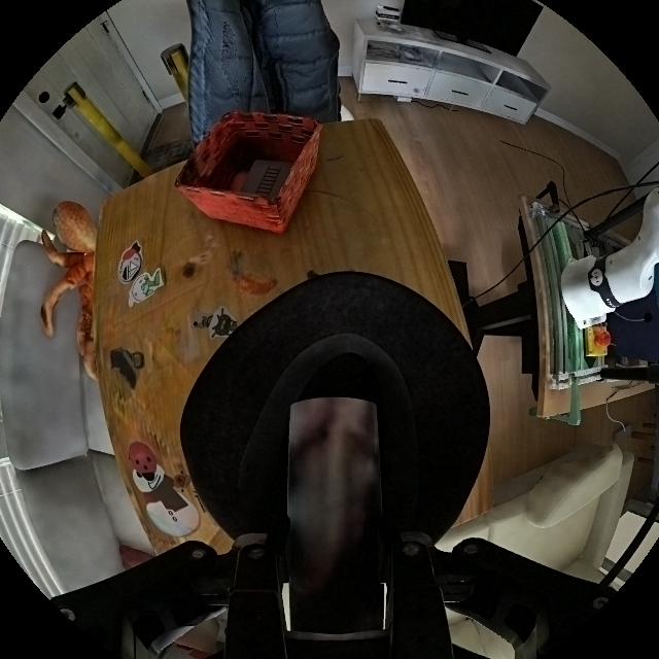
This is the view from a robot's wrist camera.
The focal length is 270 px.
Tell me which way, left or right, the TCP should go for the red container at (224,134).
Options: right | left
left
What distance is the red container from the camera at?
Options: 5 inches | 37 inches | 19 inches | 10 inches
10 inches
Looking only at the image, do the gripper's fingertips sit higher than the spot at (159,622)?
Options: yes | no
yes
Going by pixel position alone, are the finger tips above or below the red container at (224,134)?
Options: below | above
below
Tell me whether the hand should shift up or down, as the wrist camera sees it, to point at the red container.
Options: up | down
up
